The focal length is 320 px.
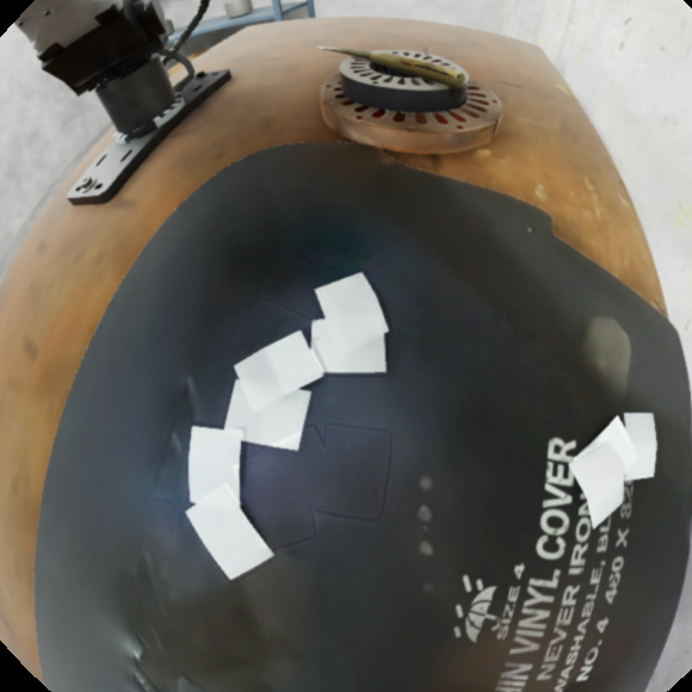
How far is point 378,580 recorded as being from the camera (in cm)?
8.8

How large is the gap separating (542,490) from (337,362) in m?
0.09

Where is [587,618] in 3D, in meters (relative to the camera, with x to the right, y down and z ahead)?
(0.094, 0.111, 0.069)

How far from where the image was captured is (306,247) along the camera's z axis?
0.14m

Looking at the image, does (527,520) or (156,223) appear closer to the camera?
(527,520)

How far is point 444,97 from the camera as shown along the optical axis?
0.483ft

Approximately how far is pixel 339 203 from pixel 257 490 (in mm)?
131

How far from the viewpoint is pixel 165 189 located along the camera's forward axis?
6.85 inches

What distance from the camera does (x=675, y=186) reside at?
0.14 metres

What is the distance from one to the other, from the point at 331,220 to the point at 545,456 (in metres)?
0.14

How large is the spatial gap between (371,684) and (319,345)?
134 mm

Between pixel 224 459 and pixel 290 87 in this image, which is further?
pixel 290 87

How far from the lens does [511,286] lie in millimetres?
123

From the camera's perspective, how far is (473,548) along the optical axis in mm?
89

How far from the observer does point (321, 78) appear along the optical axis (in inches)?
8.59

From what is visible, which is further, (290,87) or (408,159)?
(290,87)

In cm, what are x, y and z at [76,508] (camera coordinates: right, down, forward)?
(-12.7, 7.7, 10.1)
